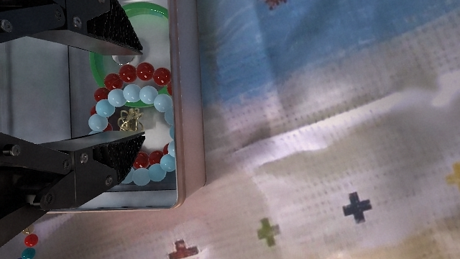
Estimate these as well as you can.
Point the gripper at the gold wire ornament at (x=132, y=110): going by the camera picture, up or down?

down

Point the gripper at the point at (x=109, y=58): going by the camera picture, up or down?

up

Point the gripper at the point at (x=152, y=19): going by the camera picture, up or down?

up

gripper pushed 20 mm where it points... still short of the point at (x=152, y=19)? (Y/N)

Y

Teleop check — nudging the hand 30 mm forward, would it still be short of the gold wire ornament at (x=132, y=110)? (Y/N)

N

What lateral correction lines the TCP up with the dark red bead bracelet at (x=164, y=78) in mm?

right by 21 mm

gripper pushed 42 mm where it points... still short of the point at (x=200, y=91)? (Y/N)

N

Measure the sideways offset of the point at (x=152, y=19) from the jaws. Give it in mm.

right by 3 mm

